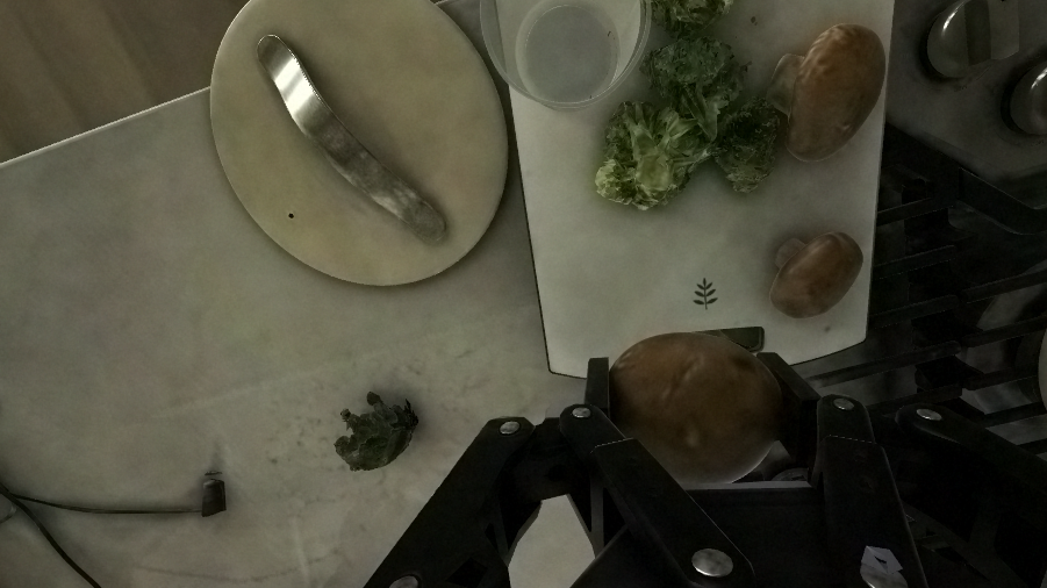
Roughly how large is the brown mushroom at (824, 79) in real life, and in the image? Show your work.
Real span: about 4.6 cm
Opposite edges: (808, 51), (856, 132)
Span in the image = sqrt((856 - 808)^2 + (132 - 51)^2) = 94 px
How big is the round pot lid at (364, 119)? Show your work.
Real span: about 19.9 cm
Opposite edges: (259, 225), (458, 26)
Span in the image = sqrt((458 - 259)^2 + (225 - 26)^2) = 281 px
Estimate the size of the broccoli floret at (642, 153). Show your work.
Real span: about 5.3 cm
Opposite edges: (605, 142), (695, 171)
Span in the image = sqrt((695 - 605)^2 + (171 - 142)^2) = 95 px
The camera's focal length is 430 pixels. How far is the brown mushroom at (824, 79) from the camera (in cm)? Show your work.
Depth = focal length * real span / span in the image = 430 * 4.6 / 94 = 21.0 cm
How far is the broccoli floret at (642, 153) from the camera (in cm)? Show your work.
Depth = focal length * real span / span in the image = 430 * 5.3 / 95 = 24.0 cm
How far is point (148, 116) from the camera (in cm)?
30.4
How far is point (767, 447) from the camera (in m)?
0.132
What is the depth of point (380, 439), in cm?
32.7
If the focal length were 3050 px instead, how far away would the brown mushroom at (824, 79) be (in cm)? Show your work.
Depth = focal length * real span / span in the image = 3050 * 4.6 / 94 = 149.3 cm
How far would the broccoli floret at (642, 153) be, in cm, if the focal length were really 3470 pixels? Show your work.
Depth = focal length * real span / span in the image = 3470 * 5.3 / 95 = 193.6 cm
